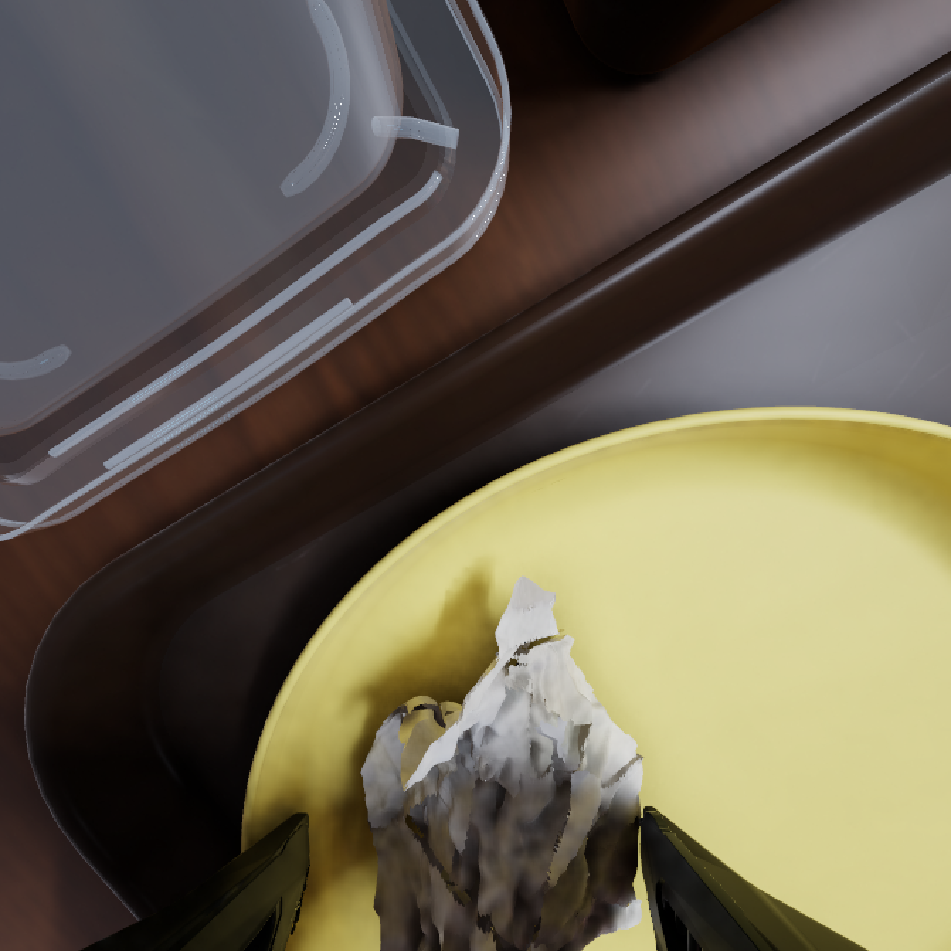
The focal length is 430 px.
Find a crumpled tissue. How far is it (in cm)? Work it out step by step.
Pixel: (495, 829)
Opposite edges: (377, 879), (637, 860)
Span in the image = sqrt((637 - 377)**2 + (879 - 860)**2) = 261 px
True span ~ 5.4 cm
Depth = focal length * true span / span in the image = 430 * 5.4 / 261 = 8.9 cm
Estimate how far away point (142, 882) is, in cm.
9.5
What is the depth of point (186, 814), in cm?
10.4
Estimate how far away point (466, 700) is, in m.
0.068
